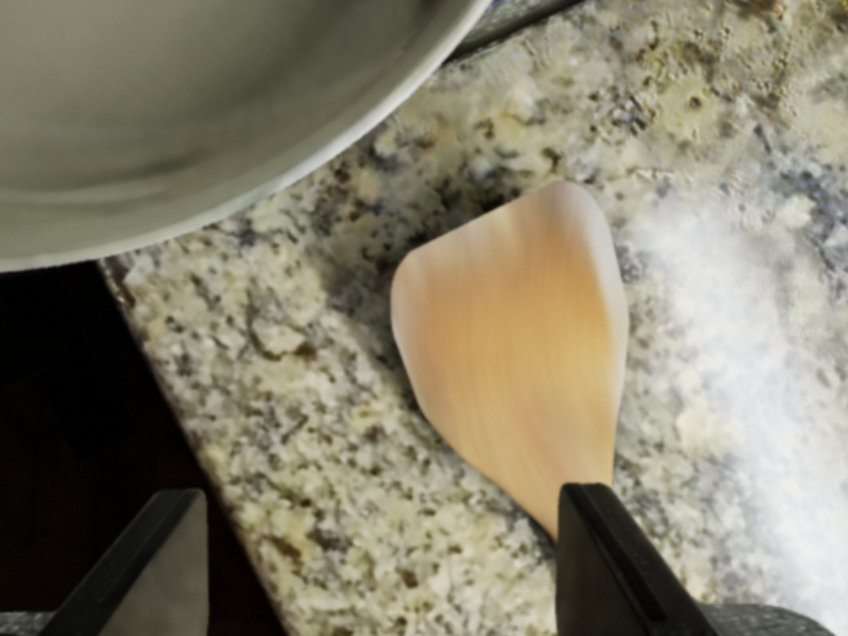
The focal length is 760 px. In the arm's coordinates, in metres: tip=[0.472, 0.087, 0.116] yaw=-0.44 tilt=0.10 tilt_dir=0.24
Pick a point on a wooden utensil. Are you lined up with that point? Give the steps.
Wooden utensil: pixel (509, 384)
Spot straight below the gripper: (356, 353)
Error right in the image ~ 0.057 m
Error up in the image ~ -0.011 m
Image right, in the arm's axes = (cos(yaw), sin(yaw)) = (cos(-0.44), sin(-0.44)) = (0.905, -0.426)
Image up, in the arm's axes = (-sin(yaw), cos(yaw)) = (0.426, 0.905)
Move = error right * image right + error up * image up = 0.057 * (0.905, -0.426) + (-0.011) * (0.426, 0.905) = (0.047, -0.034) m
New position = tip + move = (0.472, 0.087) + (0.047, -0.034) = (0.519, 0.053) m
Distance to move = sqrt(0.047**2 + (-0.034)**2) = 0.058 m
Lined up (within 0.02 m)? 0.058 >= 0.02, so no
